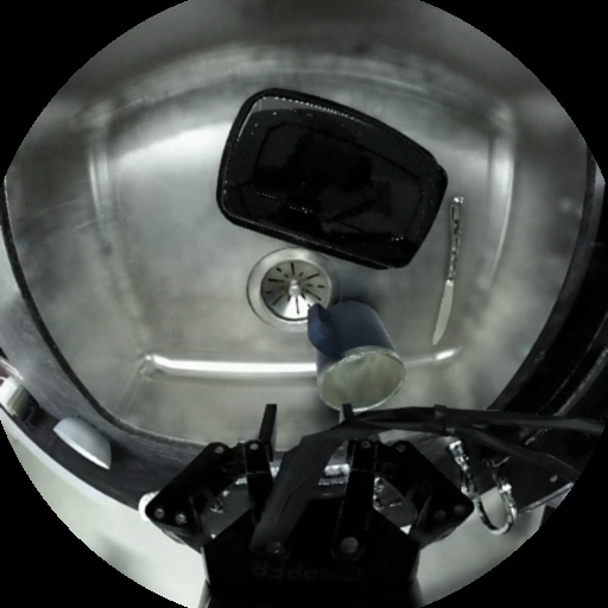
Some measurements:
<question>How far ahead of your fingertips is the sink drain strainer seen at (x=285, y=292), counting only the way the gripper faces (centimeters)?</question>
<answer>The sink drain strainer seen at (x=285, y=292) is 16.2 centimeters ahead.</answer>
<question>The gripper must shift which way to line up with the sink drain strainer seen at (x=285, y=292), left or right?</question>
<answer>Left!</answer>
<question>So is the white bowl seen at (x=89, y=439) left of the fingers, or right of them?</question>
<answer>I'm going with left.</answer>
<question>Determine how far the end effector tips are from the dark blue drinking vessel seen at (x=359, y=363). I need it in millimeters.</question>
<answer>156 millimeters, roughly.</answer>
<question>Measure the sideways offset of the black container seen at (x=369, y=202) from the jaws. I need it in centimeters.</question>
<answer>My estimate is 5.0 centimeters to the right.</answer>
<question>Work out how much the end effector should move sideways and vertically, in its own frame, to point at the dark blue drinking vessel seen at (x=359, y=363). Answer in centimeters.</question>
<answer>To center the dark blue drinking vessel seen at (x=359, y=363) on the tool axis, the gripper moves 7.0 centimeters to the right and 3.0 centimeters down.</answer>
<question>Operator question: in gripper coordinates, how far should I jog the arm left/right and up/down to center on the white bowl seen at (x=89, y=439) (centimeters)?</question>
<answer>Aligning the claw with the white bowl seen at (x=89, y=439) in the tool frame takes 32.4 centimeters to the left and 13.0 centimeters down.</answer>
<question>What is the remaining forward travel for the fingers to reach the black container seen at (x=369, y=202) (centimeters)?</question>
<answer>4.9 centimeters forward.</answer>
